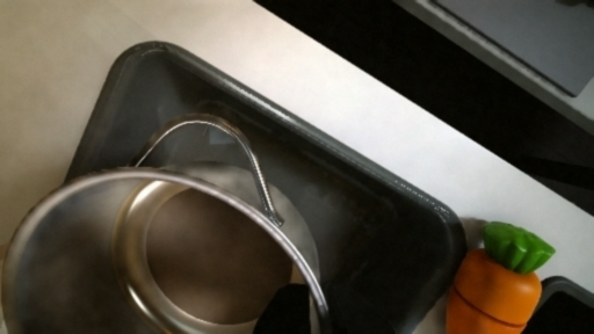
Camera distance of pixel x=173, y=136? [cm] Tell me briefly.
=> In camera coordinates, pixel x=173, y=136 has a depth of 20.3 cm.
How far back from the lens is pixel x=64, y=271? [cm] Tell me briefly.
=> Pixel x=64, y=271 appears at a camera distance of 11.4 cm.
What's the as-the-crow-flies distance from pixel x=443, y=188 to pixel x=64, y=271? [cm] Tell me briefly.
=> The distance of pixel x=443, y=188 from pixel x=64, y=271 is about 20.0 cm.
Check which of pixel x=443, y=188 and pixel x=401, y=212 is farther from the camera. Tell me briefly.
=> Of pixel x=443, y=188 and pixel x=401, y=212, the camera is farther from pixel x=401, y=212.
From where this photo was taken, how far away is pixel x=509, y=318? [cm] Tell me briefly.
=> In camera coordinates, pixel x=509, y=318 has a depth of 13.6 cm.
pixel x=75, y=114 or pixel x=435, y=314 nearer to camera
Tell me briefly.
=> Of the two, pixel x=75, y=114 and pixel x=435, y=314, the one nearest the camera is pixel x=75, y=114.
